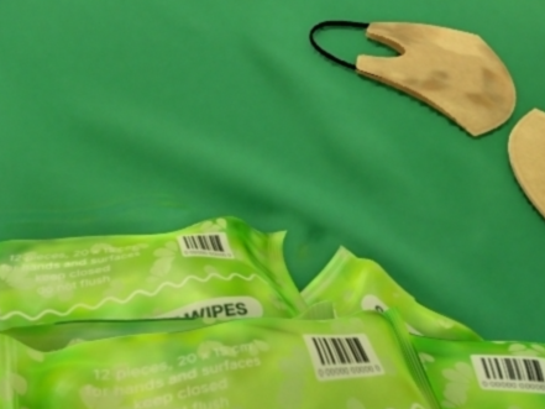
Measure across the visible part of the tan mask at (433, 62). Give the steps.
True span ≈ 13.3 cm
Edges: (356, 22), (514, 106)
Apparent span = √((514 - 356)² + (106 - 22)²) = 179 px
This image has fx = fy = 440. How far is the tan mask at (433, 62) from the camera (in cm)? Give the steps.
Depth = focal length × true span / apparent span = 440 × 13.3 / 179 = 32.7 cm
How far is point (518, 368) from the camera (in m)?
0.165
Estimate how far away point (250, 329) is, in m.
0.134
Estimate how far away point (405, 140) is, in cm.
28.1
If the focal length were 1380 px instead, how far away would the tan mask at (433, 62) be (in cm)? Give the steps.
Depth = focal length × true span / apparent span = 1380 × 13.3 / 179 = 102.5 cm
